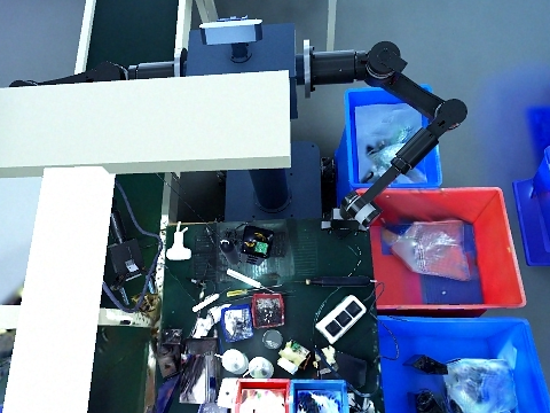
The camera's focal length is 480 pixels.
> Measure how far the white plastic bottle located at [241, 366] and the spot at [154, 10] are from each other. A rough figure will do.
169cm.
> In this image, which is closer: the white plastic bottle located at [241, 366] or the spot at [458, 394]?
The white plastic bottle located at [241, 366].
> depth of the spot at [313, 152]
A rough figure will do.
246cm.
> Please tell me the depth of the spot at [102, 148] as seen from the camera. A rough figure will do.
70cm.
